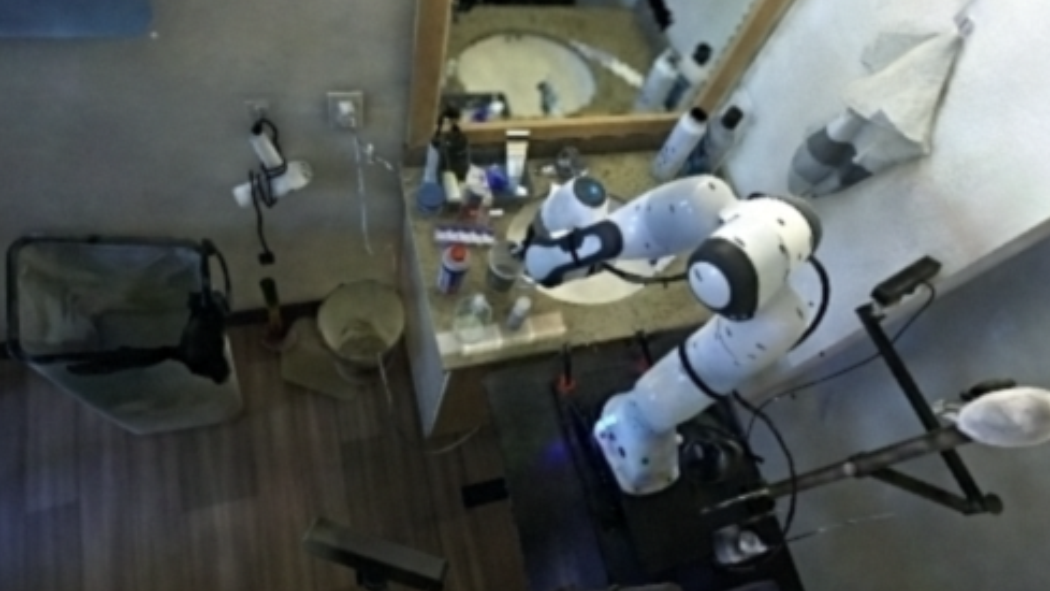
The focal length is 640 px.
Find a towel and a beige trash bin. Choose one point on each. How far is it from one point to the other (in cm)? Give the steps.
Towel: at (838, 157), depth: about 139.7 cm
Beige trash bin: at (344, 323), depth: about 215.2 cm
Offset across the image: about 139.4 cm
Depth offset = 215.2 - 139.7 = 75.5 cm
Straight-line distance = sqrt(offset across the image^2 + depth offset^2) = sqrt(139.4^2 + 75.5^2) = 158.5 cm
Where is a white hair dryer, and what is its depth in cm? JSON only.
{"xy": [282, 175], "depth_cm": 147.8}
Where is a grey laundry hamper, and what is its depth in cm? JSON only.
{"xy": [144, 368], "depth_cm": 153.3}
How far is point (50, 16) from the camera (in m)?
1.038
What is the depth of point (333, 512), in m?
2.018
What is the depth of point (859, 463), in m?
1.162
